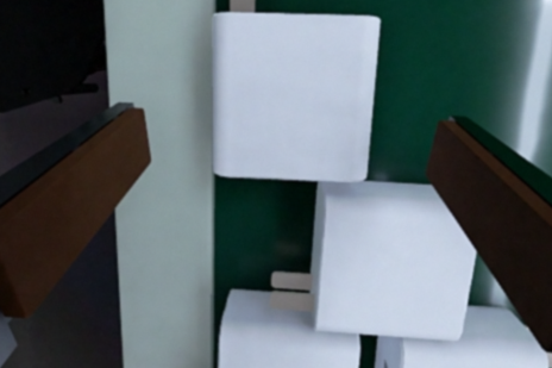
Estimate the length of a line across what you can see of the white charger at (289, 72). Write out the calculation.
Physical size ≈ 4.8 cm
Edge pixels: (213, 66), (374, 79)
Apparent size = √((374 - 213)² + (79 - 66)²) = 162 px
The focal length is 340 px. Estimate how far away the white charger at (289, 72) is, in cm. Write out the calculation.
Depth = focal length × physical size / apparent size = 340 × 4.8 / 162 = 10.1 cm
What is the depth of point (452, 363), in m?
0.12
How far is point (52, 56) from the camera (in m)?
0.51
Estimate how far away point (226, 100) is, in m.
0.10
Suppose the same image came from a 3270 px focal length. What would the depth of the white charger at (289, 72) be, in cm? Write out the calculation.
Depth = focal length × physical size / apparent size = 3270 × 4.8 / 162 = 96.9 cm
